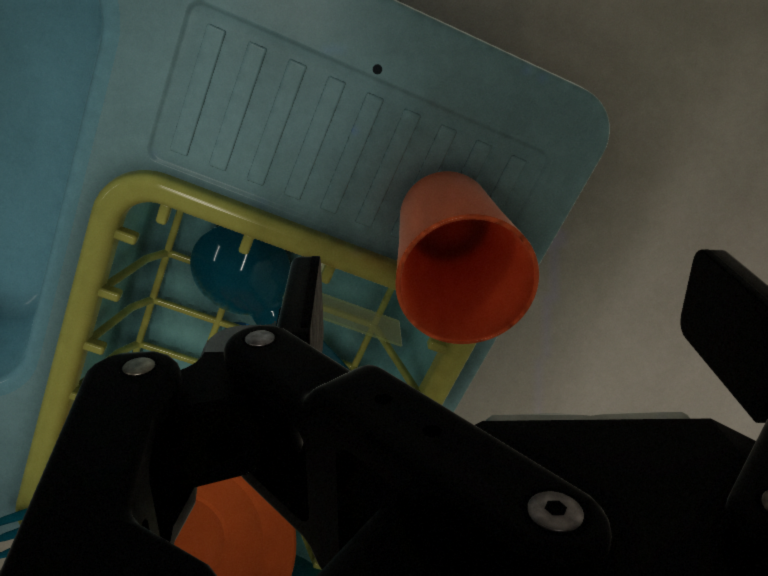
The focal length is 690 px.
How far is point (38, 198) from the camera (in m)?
0.290
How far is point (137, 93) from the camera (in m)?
0.225
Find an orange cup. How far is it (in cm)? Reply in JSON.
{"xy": [457, 288], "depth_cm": 23.0}
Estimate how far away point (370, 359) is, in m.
0.331
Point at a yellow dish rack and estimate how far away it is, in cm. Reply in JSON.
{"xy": [112, 222], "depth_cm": 23.7}
